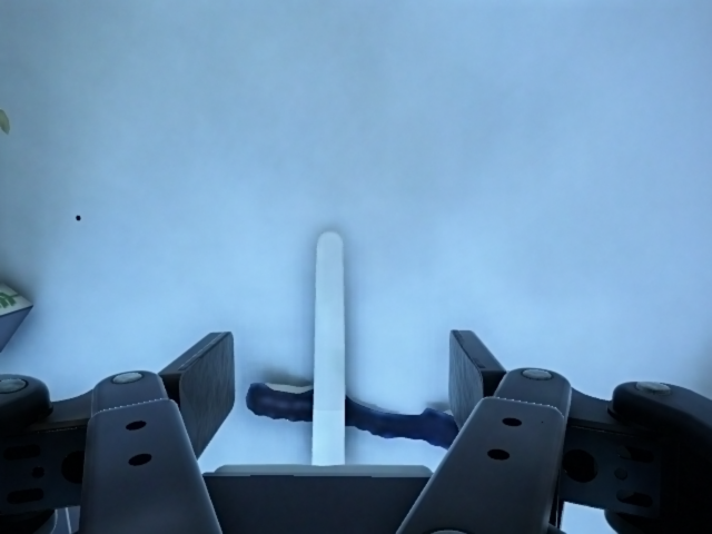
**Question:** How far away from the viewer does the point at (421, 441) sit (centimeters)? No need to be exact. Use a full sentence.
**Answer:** Measured from the camera, the point at (421, 441) is 18 centimeters away.

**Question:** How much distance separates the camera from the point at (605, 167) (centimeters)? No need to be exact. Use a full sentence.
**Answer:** The camera sees the point at (605, 167) at a depth of 17 centimeters.

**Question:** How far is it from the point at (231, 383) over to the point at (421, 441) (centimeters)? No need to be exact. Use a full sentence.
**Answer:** The point at (231, 383) and the point at (421, 441) sit about 8 centimeters from each other.

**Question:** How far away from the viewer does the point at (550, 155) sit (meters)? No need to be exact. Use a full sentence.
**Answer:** Measured from the camera, the point at (550, 155) is 0.17 meters away.

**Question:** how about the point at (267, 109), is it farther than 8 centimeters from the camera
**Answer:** Yes.

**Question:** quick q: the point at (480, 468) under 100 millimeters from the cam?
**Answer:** Yes.

